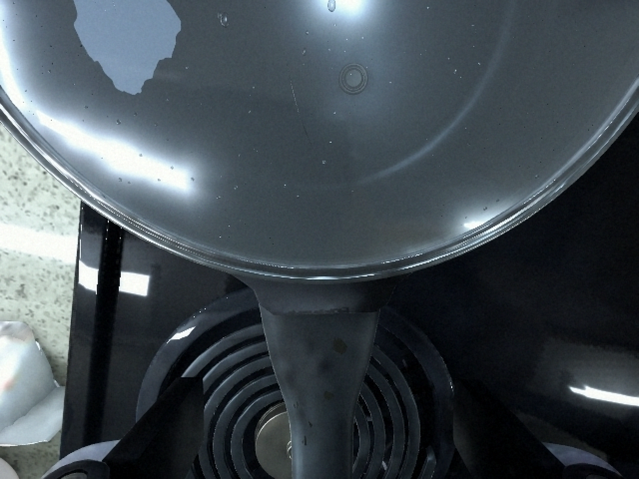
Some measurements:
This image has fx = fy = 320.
Q1. Depth of the spot at x=468, y=290 from the viewer in cm?
A1. The spot at x=468, y=290 sits about 21.5 cm away.

Q2. camera to the spot at x=145, y=362 distance pls
Measure in cm.
A2. 22.2 cm from the camera.

Q3. What's the range from the camera to the spot at x=618, y=233 in cm?
A3. Maybe 21.0 cm.

Q4. Depth of the spot at x=503, y=246 from the viewer in cm?
A4. 20.9 cm, roughly.

